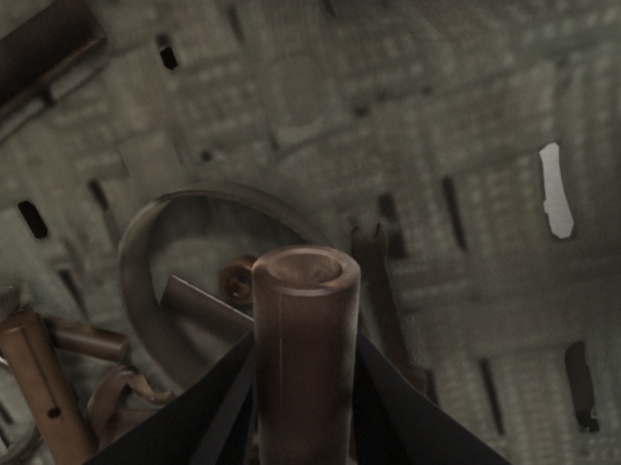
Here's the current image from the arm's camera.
(1) Compute the norm of the vector from the surface at (321, 106) to the small brown rod located at (81, 334). I need it in mm. Tell me briefly.
Solution: ~178mm
(2) Quick one: the small brown rod located at (81, 334) nearer the lens than the surface at (321, 106)?
Solution: no
(3) How far away does the surface at (184, 346) sit from the point where this was shot? I need it in mm. Tell me briefly.
Solution: 222mm or so.
